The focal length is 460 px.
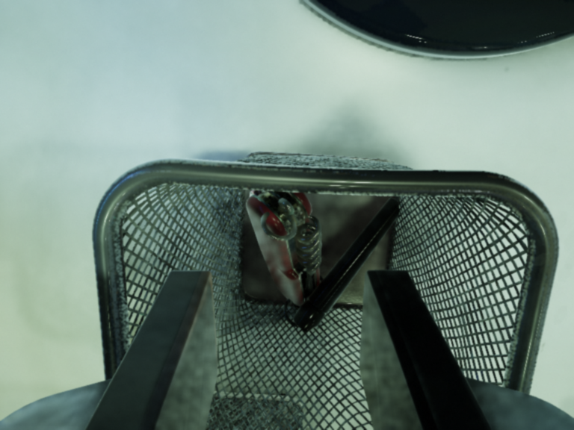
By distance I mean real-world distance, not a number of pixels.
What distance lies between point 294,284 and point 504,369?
81 mm

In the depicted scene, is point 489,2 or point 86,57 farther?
point 86,57

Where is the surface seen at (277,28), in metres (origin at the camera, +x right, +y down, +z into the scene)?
(-0.004, -0.076, 0.187)

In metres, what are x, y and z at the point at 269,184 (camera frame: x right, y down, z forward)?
(-0.003, -0.006, 0.090)

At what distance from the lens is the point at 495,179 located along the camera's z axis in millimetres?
88

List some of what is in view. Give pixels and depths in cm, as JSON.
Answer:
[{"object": "gray pen holder", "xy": [337, 201], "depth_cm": 9.0}]

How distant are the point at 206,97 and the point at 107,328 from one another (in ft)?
0.399

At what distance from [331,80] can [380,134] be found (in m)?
0.031

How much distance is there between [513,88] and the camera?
18.7 cm

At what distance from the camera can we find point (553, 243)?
0.091 meters

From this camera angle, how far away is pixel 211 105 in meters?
0.198

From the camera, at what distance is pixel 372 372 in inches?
2.78

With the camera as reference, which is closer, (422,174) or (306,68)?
(422,174)

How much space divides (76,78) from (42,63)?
0.016 meters

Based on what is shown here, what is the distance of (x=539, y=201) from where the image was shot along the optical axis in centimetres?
8.9

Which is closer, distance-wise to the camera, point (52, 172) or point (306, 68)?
point (306, 68)

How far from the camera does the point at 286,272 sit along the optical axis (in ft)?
0.541

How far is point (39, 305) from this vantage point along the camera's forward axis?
23.1cm
